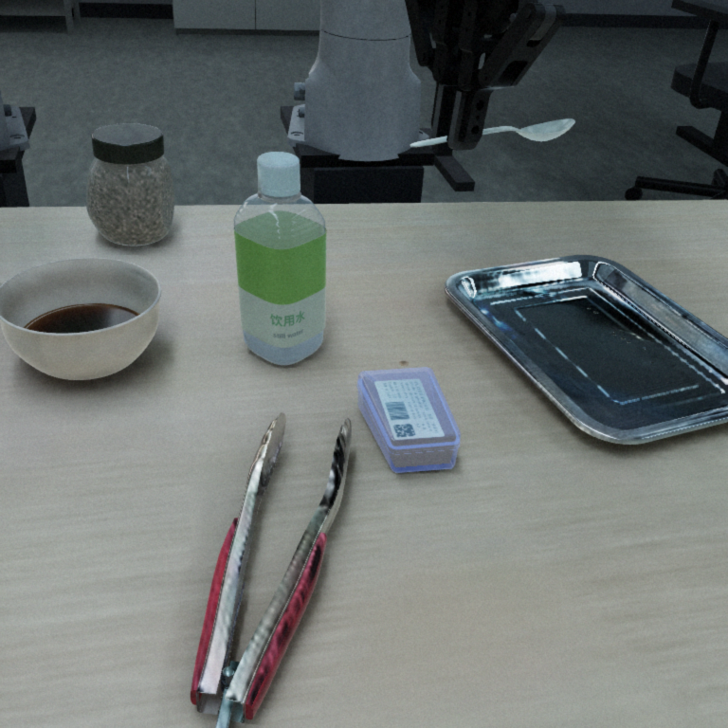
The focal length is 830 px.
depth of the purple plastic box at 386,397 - 0.569m.
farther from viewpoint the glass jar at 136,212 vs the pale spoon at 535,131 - The glass jar.
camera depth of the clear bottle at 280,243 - 0.591m.
